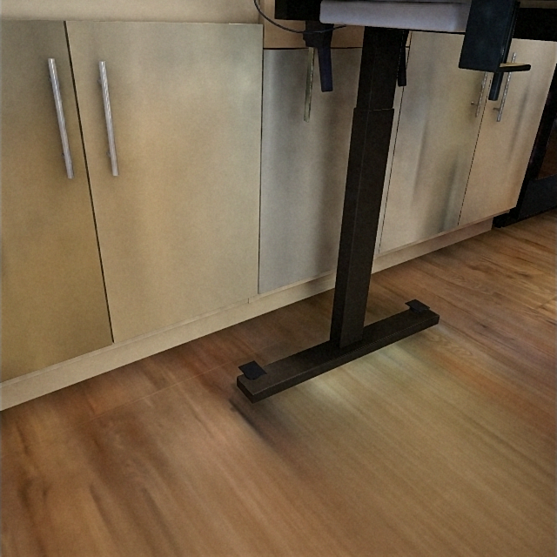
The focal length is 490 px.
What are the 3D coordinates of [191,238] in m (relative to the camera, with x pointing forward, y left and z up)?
(1.118, 0.196, 0.091)

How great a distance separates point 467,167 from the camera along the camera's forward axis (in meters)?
1.680

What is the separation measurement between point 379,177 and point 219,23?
17.62 inches

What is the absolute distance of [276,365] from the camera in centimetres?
118.0

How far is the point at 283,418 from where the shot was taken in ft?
3.634

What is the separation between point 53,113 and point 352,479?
86.6 cm

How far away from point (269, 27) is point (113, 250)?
56.1 centimetres

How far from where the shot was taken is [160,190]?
102.3 cm

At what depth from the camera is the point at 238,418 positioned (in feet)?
3.617

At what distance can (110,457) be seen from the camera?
0.995 meters

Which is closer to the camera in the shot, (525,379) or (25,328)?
(25,328)

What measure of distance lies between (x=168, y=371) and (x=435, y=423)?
64.7 cm

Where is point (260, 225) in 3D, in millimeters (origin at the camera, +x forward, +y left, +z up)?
(1227, 44, 131)

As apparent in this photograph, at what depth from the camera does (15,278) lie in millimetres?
917

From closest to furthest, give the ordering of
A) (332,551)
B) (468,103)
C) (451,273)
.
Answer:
(332,551)
(468,103)
(451,273)

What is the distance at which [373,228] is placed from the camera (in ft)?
3.700

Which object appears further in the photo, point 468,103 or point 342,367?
point 468,103
